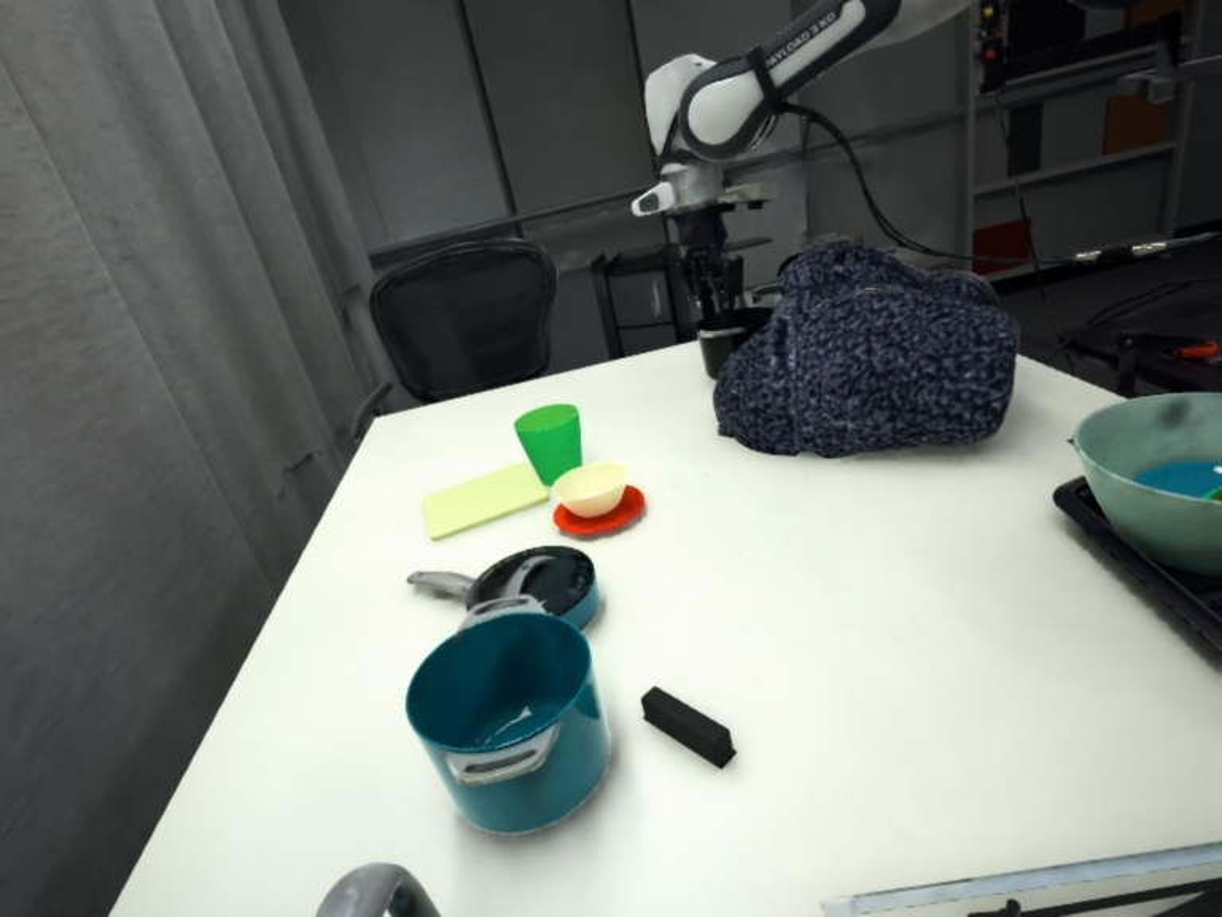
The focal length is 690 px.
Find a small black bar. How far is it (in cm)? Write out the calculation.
Position in the image: (699, 725)
Edges: (643, 696), (734, 755)
Span in pixels = √((734 − 643)² + (755 − 696)²) = 108 px
True span ≈ 6.9 cm
Distance from the camera = focal length × true span ÷ span in pixels = 690 × 6.9 ÷ 108 = 44.1 cm
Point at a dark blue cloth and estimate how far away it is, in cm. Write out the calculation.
Position in the image: (882, 357)
Edges: (757, 332), (1010, 402)
Span in pixels = √((1010 − 757)² + (402 − 332)²) = 263 px
True span ≈ 26.6 cm
Distance from the camera = focal length × true span ÷ span in pixels = 690 × 26.6 ÷ 263 = 69.8 cm
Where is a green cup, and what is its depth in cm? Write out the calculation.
Position in the image: (549, 430)
Edges: (526, 455), (580, 428)
Span in pixels = √((580 − 526)² + (455 − 428)²) = 60 px
True span ≈ 7.0 cm
Distance from the camera = focal length × true span ÷ span in pixels = 690 × 7.0 ÷ 60 = 80.5 cm
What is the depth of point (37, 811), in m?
0.667
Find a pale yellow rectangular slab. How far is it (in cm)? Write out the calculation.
Position in the image: (459, 500)
Edges: (426, 520), (539, 480)
Span in pixels = √((539 − 426)² + (520 − 480)²) = 120 px
True span ≈ 13.7 cm
Distance from the camera = focal length × true span ÷ span in pixels = 690 × 13.7 ÷ 120 = 78.8 cm
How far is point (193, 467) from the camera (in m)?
1.060
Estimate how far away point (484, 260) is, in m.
1.841
